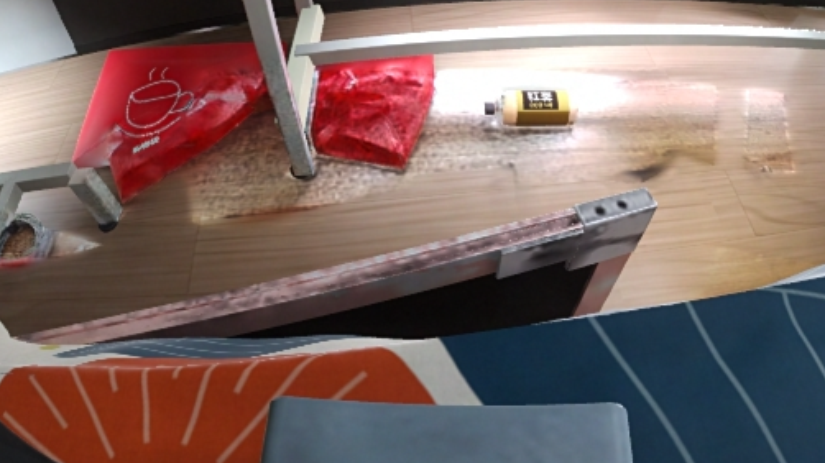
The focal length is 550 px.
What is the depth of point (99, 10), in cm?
142.9
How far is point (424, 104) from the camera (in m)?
1.312
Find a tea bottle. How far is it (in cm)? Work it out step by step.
Position in the image: (520, 100)
Edges: (484, 108), (578, 108)
Span in the image = 578 − 484 = 94 px
Actual span ≈ 21.4 cm
Depth = focal length × actual span / span in the image = 550 × 21.4 / 94 = 125.2 cm
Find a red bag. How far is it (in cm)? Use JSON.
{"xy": [179, 114], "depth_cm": 119.7}
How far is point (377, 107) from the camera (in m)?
1.271
